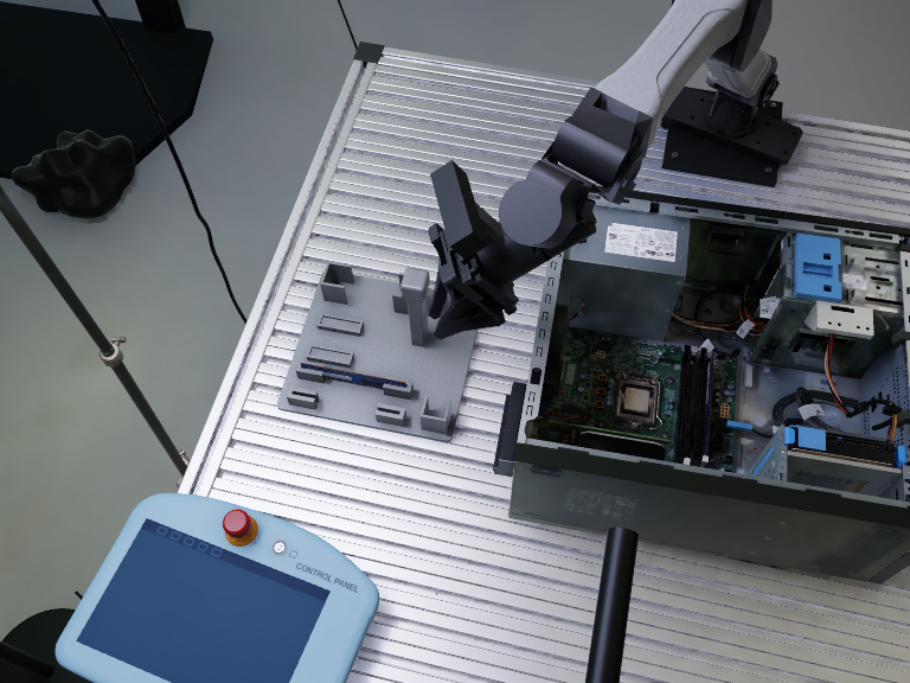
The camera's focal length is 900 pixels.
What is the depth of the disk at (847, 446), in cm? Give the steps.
True span ≈ 11.9 cm
Opposite edges: (784, 437), (906, 456)
Span in the image = sqrt((906 - 784)^2 + (456 - 437)^2) = 123 px
Distance = focal length * true span / span in the image = 900 * 11.9 / 123 = 87.1 cm
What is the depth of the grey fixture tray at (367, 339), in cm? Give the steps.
True span ≈ 22.2 cm
Opposite edges: (302, 330), (470, 363)
Span in the image = sqrt((470 - 302)^2 + (363 - 330)^2) = 171 px
Distance = focal length * true span / span in the image = 900 * 22.2 / 171 = 116.8 cm
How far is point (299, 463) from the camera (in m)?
1.080
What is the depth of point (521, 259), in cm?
84.6
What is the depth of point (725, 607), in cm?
98.9
